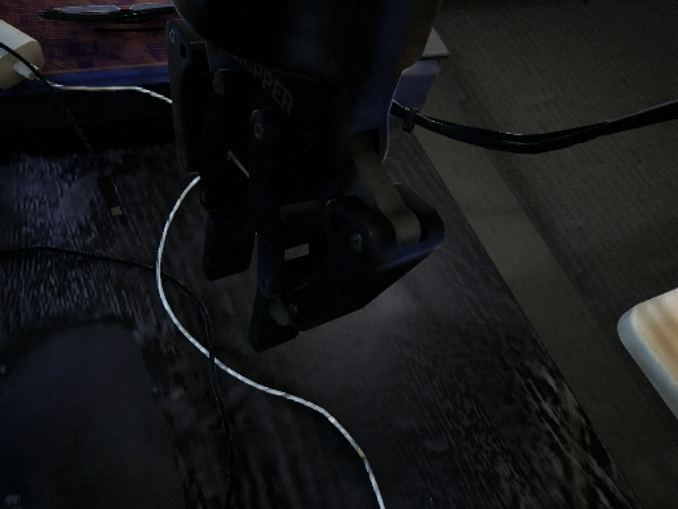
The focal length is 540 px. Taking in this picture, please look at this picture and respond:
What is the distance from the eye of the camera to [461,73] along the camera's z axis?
179.1 centimetres

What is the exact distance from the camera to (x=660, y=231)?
1.541 metres

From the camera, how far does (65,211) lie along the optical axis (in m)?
0.413

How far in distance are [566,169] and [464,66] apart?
19.43 inches

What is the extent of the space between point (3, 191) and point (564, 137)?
0.398 m

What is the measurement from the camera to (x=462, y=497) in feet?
1.136

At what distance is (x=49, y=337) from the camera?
35.9 cm

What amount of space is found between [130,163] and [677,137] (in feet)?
6.217

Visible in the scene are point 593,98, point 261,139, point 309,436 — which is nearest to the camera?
point 261,139

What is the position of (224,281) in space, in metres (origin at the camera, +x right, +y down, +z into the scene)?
(-0.085, 0.020, 0.403)

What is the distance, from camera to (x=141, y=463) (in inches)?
12.85

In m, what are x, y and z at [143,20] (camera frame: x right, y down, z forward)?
(-0.166, -0.198, 0.459)

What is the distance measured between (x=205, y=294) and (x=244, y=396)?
82 millimetres

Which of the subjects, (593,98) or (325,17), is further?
(593,98)

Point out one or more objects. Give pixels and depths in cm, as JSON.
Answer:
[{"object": "glasses", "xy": [72, 12], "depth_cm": 42.5}, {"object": "black cable", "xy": [105, 183], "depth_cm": 40.7}]

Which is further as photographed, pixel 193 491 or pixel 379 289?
pixel 193 491

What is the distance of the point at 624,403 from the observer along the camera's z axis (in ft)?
4.009

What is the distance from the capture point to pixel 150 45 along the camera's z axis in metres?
0.455
